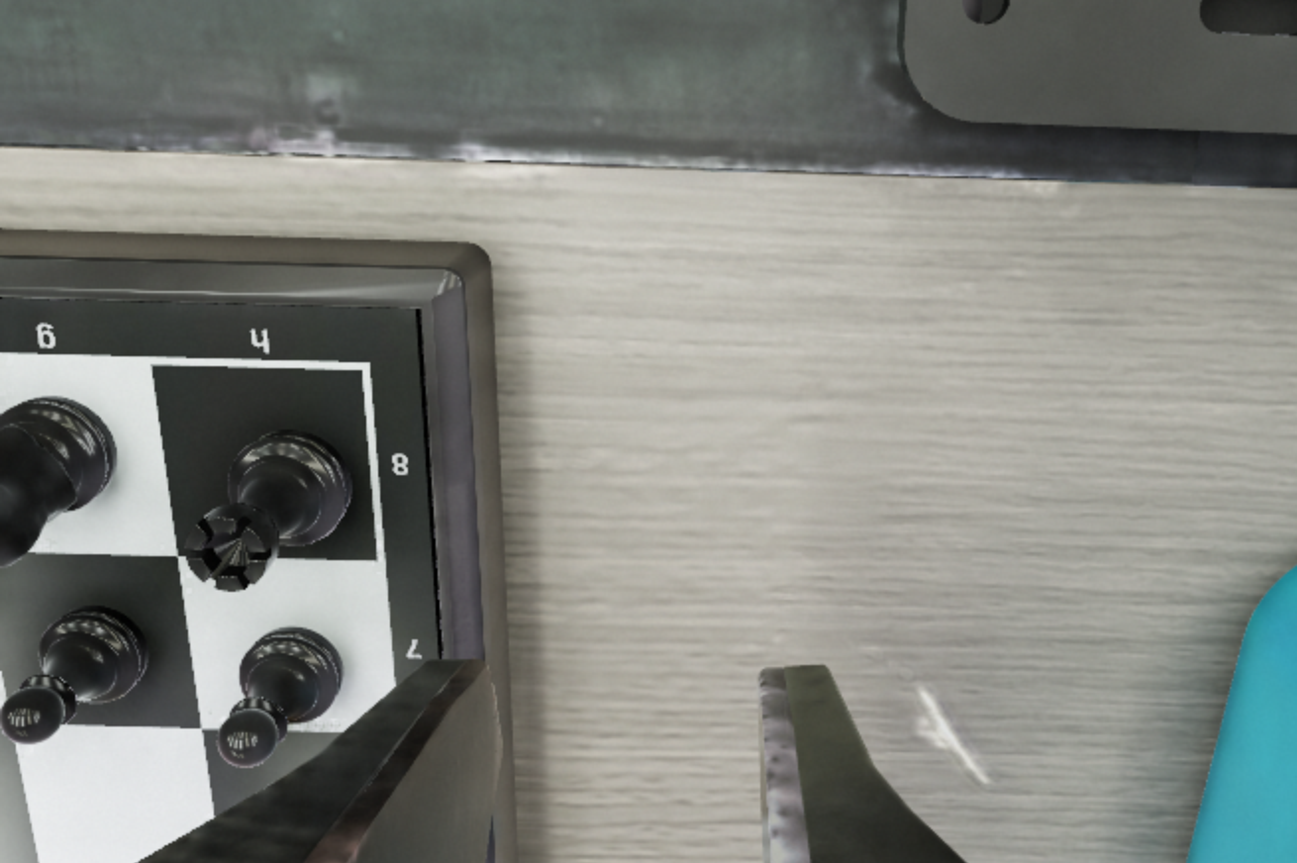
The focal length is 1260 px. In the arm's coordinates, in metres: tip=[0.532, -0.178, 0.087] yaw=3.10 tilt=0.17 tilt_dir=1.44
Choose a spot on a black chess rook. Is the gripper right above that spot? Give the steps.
Black chess rook: at (303, 495)
Where the gripper would land: (689, 477)
Offset right in the image ≈ -0.055 m
Offset up in the image ≈ 0.008 m
Image right, in the arm's axes = (cos(yaw), sin(yaw)) = (cos(3.10), sin(3.10)) = (-0.999, 0.042)
Image up, in the arm's axes = (-sin(yaw), cos(yaw)) = (-0.042, -0.999)
Move = offset right × image right + offset up × image up = -0.055 × (-0.999, 0.042) + 0.008 × (-0.042, -0.999) = (0.055, -0.010) m
Target = tip + move = (0.532, -0.178) + (0.055, -0.010) = (0.587, -0.188) m
Length of the move = √(0.055² + (-0.010)²) = 0.056 m
Lined up (within 0.02 m)? 0.056 ≥ 0.02, so no
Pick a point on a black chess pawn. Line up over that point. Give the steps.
Black chess pawn: at (299, 693)
Where the gripper would land: (689, 477)
Offset right in the image ≈ -0.060 m
Offset up in the image ≈ -0.026 m
Image right, in the arm's axes = (cos(yaw), sin(yaw)) = (cos(3.10), sin(3.10)) = (-0.999, 0.042)
Image up, in the arm's axes = (-sin(yaw), cos(yaw)) = (-0.042, -0.999)
Move = offset right × image right + offset up × image up = -0.060 × (-0.999, 0.042) + (-0.026) × (-0.042, -0.999) = (0.061, 0.023) m
Target = tip + move = (0.532, -0.178) + (0.061, 0.023) = (0.593, -0.155) m
Length of the move = √(0.061² + 0.023²) = 0.065 m
Lined up before moving (within 0.02 m)? 0.065 ≥ 0.02, so no
